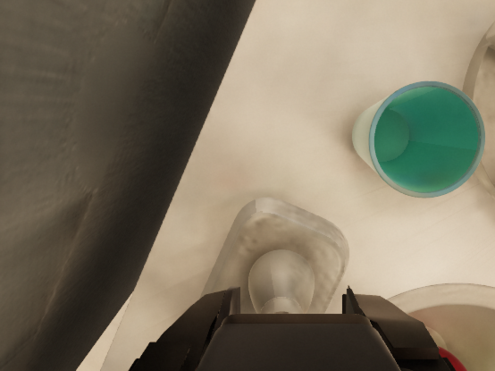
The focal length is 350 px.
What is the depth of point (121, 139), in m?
0.242
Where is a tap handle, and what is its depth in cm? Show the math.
Pixel: (291, 279)
Opposite edges: (248, 281), (314, 281)
Span in the image = 314 - 248 = 66 px
Physical span: about 2.8 cm
Depth = focal length * physical span / span in the image = 350 * 2.8 / 66 = 14.8 cm
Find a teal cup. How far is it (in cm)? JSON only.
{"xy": [442, 136], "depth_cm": 14.3}
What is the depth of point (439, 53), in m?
0.170
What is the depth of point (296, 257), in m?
0.153
